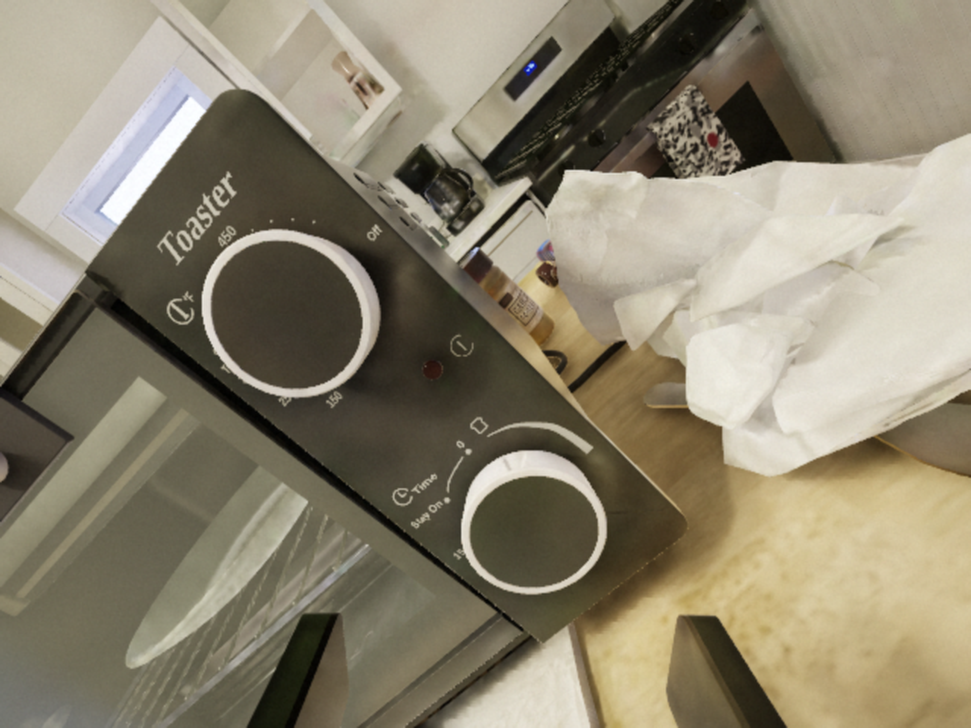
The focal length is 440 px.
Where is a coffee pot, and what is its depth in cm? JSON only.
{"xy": [448, 199], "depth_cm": 160.9}
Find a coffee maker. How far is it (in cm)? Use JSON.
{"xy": [421, 167], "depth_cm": 156.6}
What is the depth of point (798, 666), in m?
0.120
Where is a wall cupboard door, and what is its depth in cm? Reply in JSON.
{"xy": [261, 88], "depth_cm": 119.6}
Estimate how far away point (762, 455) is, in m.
0.147
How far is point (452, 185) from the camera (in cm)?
161.3
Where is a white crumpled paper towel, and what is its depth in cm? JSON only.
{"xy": [844, 285], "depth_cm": 13.3}
